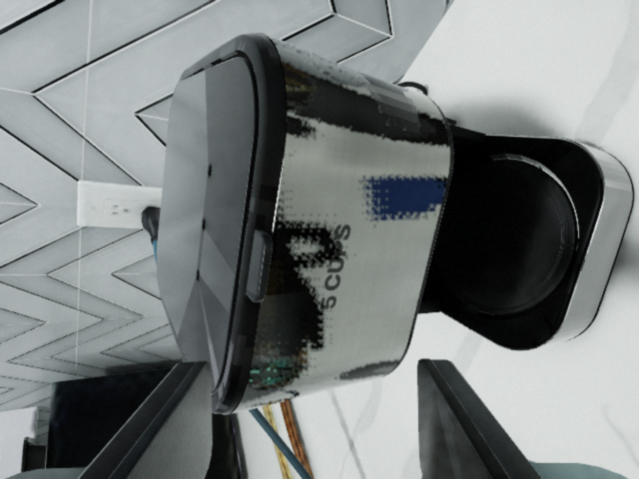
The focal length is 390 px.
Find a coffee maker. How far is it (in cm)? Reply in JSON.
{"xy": [339, 183], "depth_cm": 12.8}
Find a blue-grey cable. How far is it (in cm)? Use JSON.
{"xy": [255, 413], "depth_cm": 42.0}
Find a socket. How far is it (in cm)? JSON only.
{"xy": [108, 198], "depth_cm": 45.1}
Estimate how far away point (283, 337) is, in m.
0.132
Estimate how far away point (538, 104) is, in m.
0.302
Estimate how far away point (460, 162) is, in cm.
30.6
